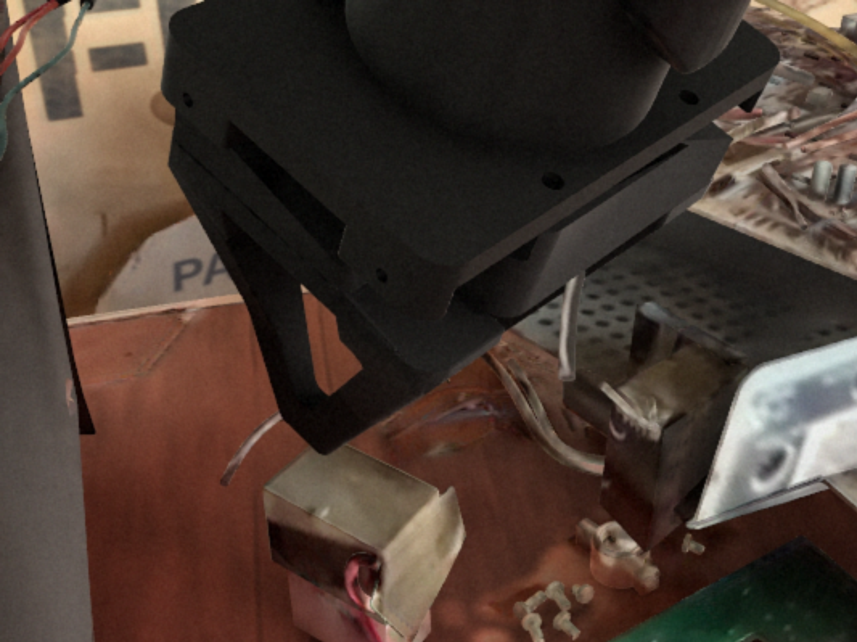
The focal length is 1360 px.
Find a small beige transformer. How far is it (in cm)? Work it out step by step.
Pixel: (391, 543)
Endpoints: (265, 516), (442, 584)
Span in pixels = √((442 − 265)² + (584 − 516)²) = 190 px
Physical span ≈ 4.9 cm
Depth = focal length × physical span ÷ span in pixels = 1360 × 4.9 ÷ 190 = 35.1 cm
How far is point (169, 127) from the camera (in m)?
0.63
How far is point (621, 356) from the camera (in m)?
0.38
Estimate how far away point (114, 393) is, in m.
0.47
